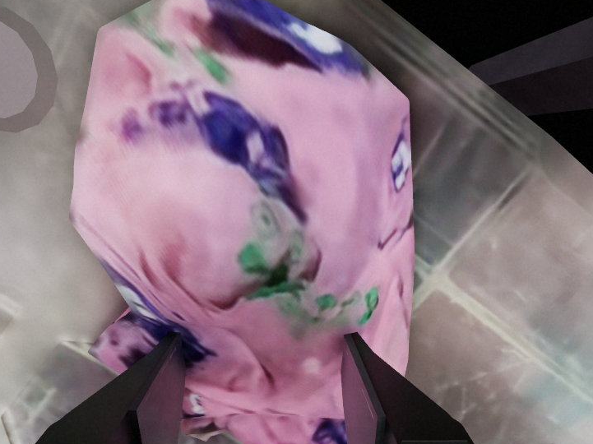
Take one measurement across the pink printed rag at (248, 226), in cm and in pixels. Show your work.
Physical size ≈ 15.1 cm
Opposite edges: (69, 213), (414, 238)
Apparent size = √((414 − 69)² + (238 − 213)²) = 346 px
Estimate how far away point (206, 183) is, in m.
0.142
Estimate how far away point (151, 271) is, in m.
0.159
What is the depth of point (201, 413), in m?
0.207
